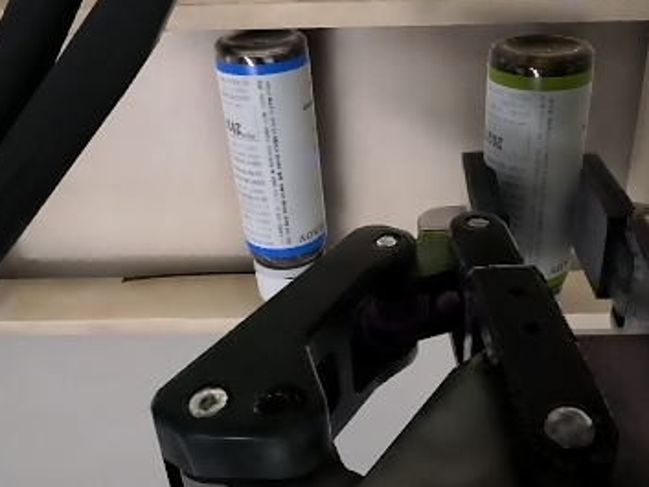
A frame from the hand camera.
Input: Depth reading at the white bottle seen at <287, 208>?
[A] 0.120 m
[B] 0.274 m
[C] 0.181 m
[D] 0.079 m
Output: [C] 0.181 m
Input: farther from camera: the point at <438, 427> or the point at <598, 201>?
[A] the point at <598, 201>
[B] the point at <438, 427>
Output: [A] the point at <598, 201>
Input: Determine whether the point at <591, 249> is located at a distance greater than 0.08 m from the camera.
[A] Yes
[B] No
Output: [A] Yes
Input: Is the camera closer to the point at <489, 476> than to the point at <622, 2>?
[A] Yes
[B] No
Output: [A] Yes
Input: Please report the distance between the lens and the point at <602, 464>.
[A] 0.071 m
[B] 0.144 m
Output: [A] 0.071 m
